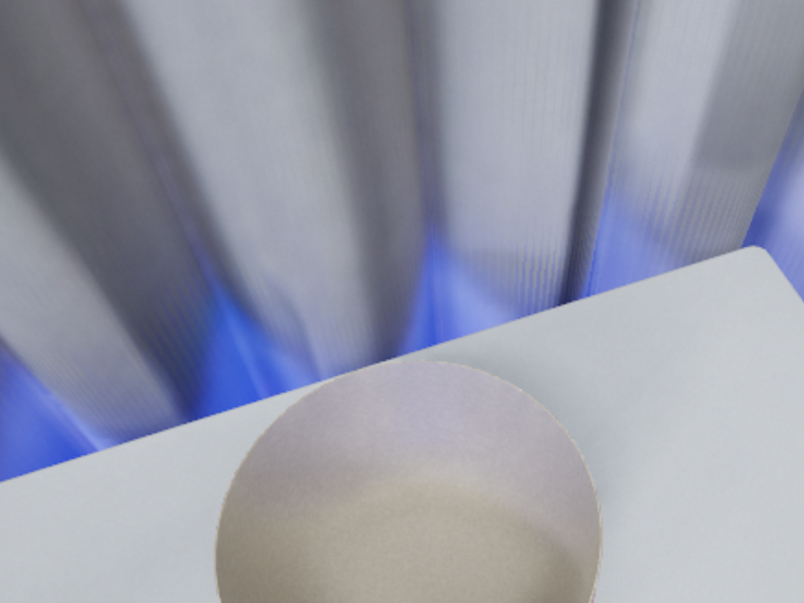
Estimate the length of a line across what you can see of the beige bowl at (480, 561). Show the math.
True span ≈ 15.0 cm
Opposite edges: (213, 548), (603, 548)
Apparent span = 603 - 213 = 390 px
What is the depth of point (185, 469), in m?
0.45
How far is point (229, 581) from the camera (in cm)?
31.6
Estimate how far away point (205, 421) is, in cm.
46.1
